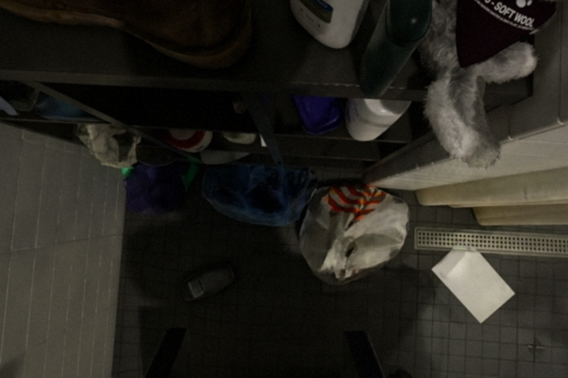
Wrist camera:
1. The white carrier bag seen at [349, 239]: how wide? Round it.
I'd put it at 30 centimetres.
